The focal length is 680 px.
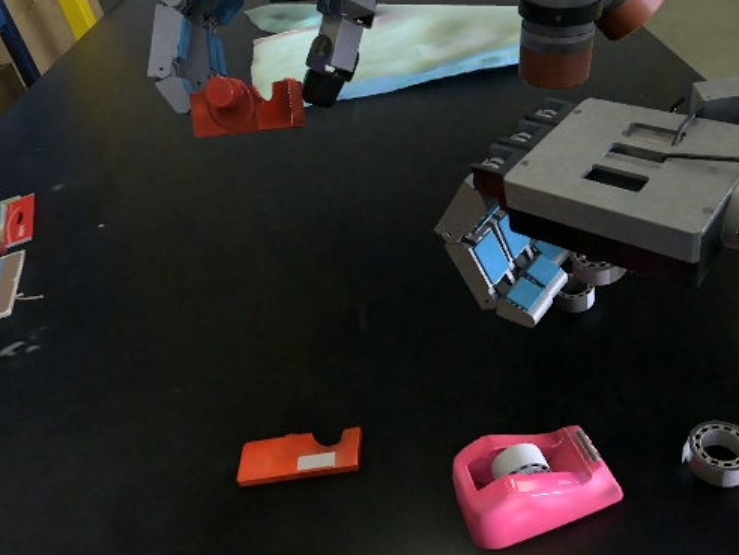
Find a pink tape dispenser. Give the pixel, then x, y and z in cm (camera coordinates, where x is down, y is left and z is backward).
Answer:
(561,492), at (13.3, -11.9, -42.3)

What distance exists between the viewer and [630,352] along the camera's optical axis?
0.540 metres

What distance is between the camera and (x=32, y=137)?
121.0cm

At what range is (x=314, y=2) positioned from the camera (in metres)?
1.574

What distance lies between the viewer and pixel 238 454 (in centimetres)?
54.9

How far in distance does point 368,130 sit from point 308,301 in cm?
37.3

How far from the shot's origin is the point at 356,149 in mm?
927

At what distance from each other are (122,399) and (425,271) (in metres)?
0.301

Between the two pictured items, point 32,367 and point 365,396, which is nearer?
point 365,396

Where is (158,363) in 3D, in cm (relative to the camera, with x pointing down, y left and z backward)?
(7.9, 19.5, -65.8)

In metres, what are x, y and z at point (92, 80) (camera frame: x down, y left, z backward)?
(-0.398, 0.556, -1.409)

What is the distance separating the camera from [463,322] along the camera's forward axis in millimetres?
611

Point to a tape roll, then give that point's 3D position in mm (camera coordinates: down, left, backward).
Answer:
[709, 436], at (108, -231, -453)

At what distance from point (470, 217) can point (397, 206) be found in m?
0.365

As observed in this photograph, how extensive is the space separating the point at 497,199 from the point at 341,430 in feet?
0.761

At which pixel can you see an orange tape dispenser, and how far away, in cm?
(241,104), 53.7 cm

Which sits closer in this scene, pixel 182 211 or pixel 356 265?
pixel 356 265

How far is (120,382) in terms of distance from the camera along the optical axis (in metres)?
0.648

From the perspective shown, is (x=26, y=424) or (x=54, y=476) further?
(x=26, y=424)

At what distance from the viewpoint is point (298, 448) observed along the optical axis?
0.529m
